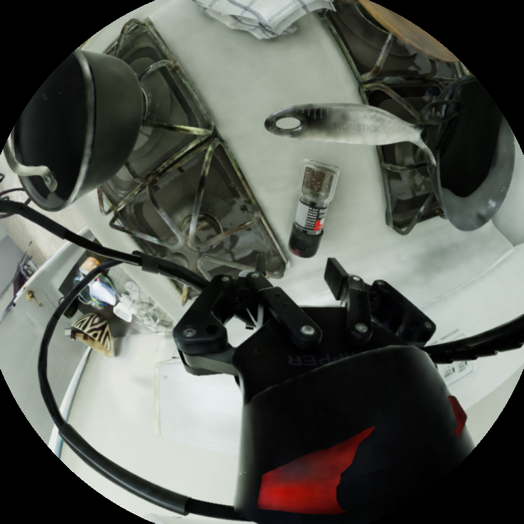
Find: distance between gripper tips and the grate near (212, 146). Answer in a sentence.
The grate near (212, 146) is located 5.8 in from the end effector's fingertips.
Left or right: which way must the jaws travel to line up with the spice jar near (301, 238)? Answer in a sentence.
Aligning the TCP with the spice jar requires a shift to the right.
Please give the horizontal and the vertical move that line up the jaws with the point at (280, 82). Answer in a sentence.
Before approaching the point at (280, 82), the arm must first move 0.4 in to the left and 7.4 in up.
